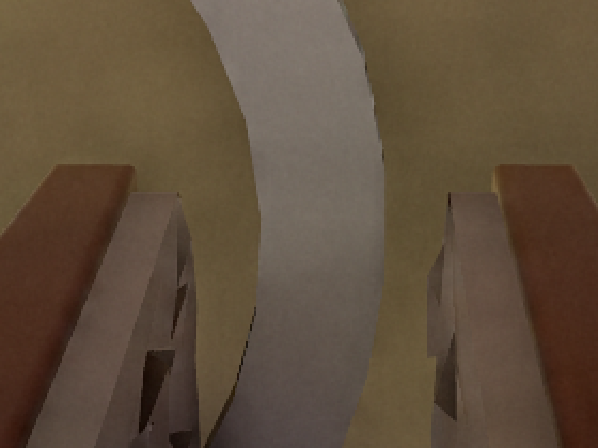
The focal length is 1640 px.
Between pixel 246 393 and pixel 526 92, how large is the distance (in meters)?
0.057

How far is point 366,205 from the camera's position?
66 millimetres

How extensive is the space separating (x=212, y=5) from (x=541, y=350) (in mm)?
21

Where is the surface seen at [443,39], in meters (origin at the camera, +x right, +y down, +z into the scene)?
(0.011, -0.013, 0.120)

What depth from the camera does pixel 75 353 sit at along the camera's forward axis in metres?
0.053

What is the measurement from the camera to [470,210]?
0.066 m

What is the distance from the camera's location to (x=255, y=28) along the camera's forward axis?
2.52 inches

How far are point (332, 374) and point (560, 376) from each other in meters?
0.021

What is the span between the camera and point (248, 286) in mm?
127

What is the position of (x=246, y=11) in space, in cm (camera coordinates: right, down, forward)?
(-0.2, -0.8, 6.4)

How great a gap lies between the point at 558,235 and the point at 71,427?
2.1 centimetres

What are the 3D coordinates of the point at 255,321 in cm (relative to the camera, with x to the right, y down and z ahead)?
(-0.2, 0.4, 6.8)

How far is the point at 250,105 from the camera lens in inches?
2.56

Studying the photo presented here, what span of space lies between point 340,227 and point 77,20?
0.192 feet

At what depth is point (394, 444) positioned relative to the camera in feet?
0.428

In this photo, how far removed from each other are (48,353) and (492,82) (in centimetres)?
7.4

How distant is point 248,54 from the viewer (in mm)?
64

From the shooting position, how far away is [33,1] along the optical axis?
0.120m
